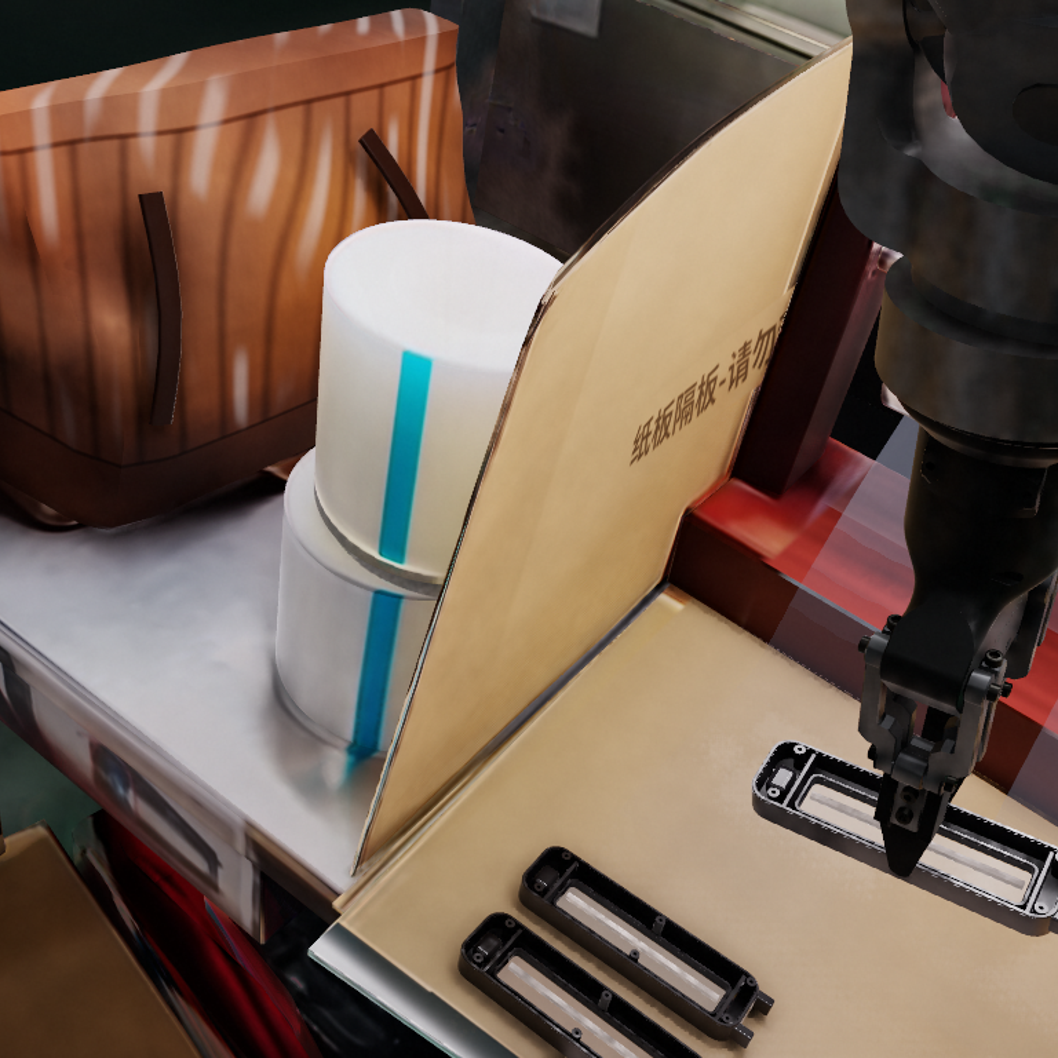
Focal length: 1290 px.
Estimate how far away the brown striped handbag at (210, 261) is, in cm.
71.8
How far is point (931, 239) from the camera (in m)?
0.322
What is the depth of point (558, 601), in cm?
65.0
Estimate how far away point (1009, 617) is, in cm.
40.2
